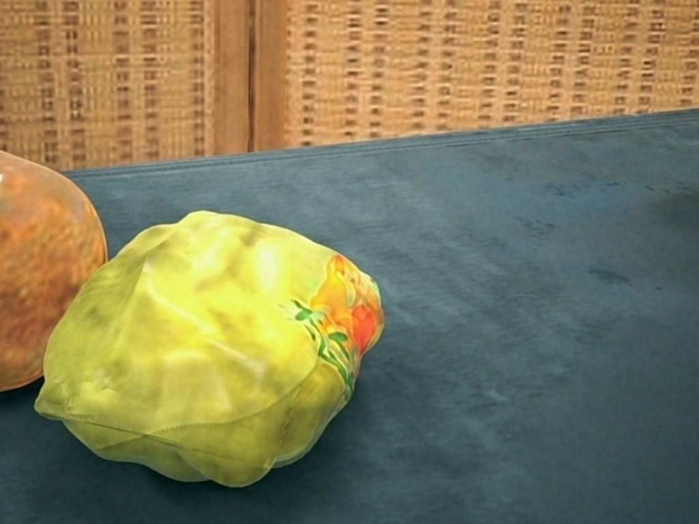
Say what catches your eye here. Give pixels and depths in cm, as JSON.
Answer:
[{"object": "yellow pouch", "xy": [251, 379], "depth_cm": 26.6}]

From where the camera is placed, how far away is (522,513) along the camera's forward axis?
0.959 feet

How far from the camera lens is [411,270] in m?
0.422

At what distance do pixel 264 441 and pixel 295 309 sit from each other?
43mm

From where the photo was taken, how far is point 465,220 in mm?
469

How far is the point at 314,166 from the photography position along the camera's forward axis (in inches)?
20.42

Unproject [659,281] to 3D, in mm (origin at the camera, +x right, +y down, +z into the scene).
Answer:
(112, 7, 424)

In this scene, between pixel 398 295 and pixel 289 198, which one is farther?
pixel 289 198

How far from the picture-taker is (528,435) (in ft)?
1.067

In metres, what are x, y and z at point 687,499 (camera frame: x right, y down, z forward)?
(0.087, 0.061, 0.301)

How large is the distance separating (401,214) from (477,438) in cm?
16.4

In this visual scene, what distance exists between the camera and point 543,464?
31.3 centimetres

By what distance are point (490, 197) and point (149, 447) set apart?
0.256 meters

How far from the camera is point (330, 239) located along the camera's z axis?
0.445 metres

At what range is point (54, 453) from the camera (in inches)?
12.06

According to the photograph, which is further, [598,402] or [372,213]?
[372,213]

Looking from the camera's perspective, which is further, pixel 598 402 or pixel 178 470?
pixel 598 402

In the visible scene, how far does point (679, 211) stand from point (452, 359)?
0.173m
